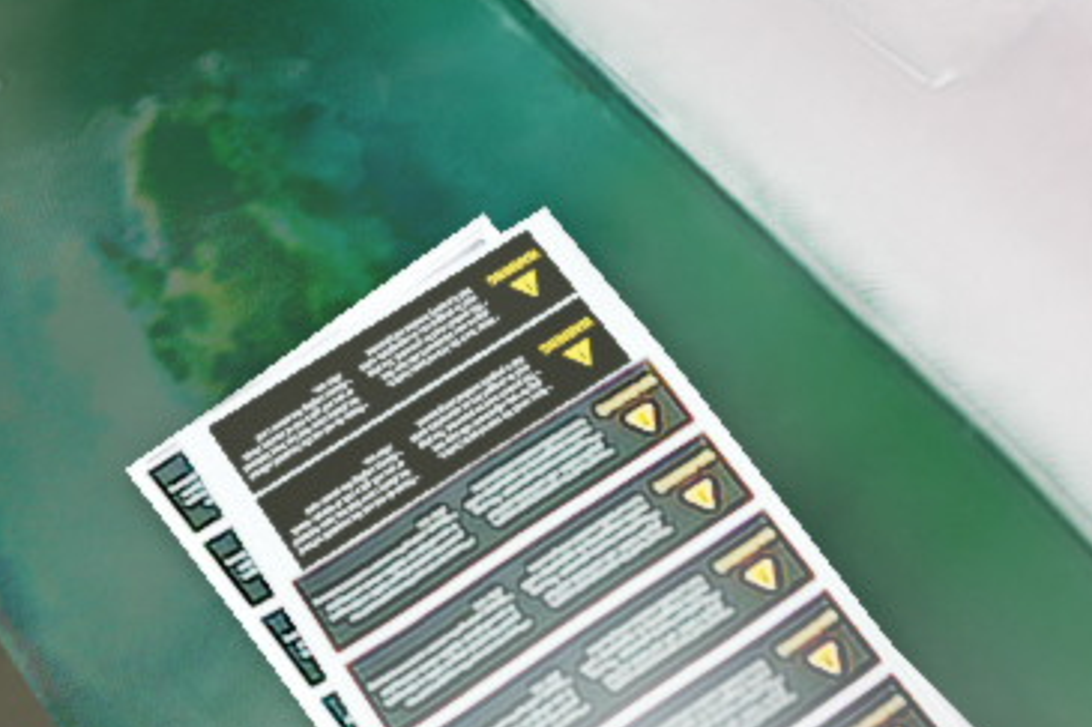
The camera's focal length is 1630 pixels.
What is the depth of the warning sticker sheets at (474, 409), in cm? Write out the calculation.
Actual size ~ 11.0 cm
Edge pixels: (278, 535), (606, 326)
Apparent size = sqrt((606 - 278)**2 + (535 - 326)**2) = 389 px
Distance from the camera = focal length * actual size / apparent size = 1630 * 11.0 / 389 = 46.1 cm
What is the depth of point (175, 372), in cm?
47.3
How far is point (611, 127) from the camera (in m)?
0.493
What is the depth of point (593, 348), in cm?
45.8
